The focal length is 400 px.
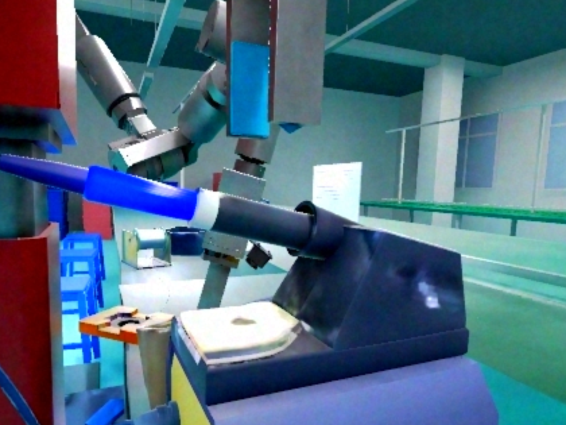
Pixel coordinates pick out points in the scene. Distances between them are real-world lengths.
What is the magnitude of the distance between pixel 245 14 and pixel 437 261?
0.536 feet

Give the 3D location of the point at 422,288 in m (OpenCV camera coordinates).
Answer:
(0.071, 0.039, 0.207)

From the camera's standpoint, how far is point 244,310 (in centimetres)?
22.2

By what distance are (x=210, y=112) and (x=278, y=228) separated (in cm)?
35.6

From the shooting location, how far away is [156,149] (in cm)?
56.9

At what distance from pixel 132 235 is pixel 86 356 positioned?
3.779 ft

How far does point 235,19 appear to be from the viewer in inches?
8.37

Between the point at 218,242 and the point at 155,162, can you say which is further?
the point at 155,162

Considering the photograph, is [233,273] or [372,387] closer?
[372,387]

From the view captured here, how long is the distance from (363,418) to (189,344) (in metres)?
0.08

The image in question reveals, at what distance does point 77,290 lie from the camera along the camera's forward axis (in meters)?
1.69

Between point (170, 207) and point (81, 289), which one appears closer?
point (170, 207)

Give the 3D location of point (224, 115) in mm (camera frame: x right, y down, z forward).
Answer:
(-76, -122, 514)

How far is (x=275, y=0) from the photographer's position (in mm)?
162

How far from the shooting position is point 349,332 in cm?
18.4

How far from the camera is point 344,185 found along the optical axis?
1293mm

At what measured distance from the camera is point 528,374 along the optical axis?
41.7 cm
